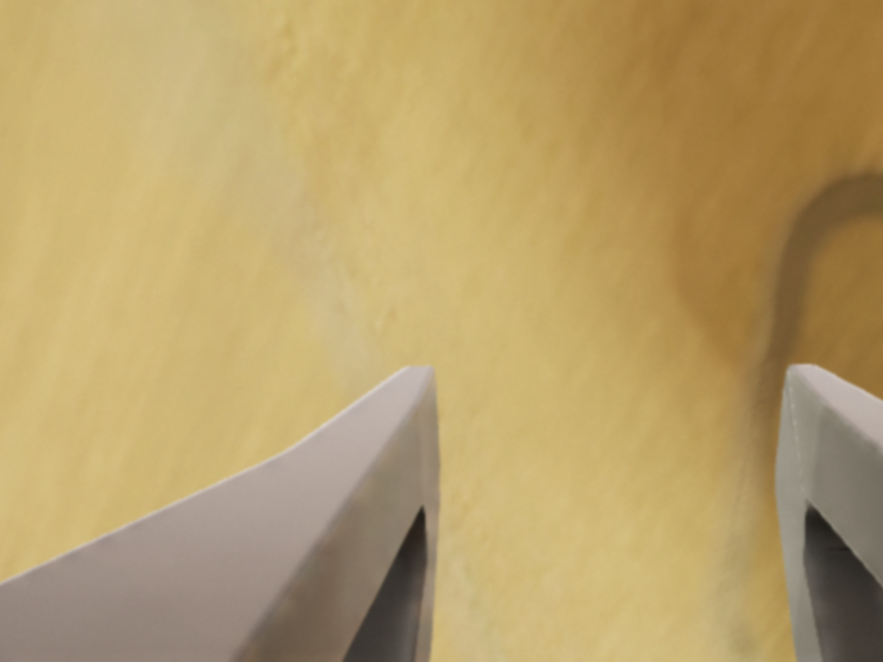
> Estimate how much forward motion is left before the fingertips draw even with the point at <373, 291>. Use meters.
0.055
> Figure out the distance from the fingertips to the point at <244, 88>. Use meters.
0.072
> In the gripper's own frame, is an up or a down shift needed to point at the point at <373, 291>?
down
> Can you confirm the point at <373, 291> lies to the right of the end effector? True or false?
false
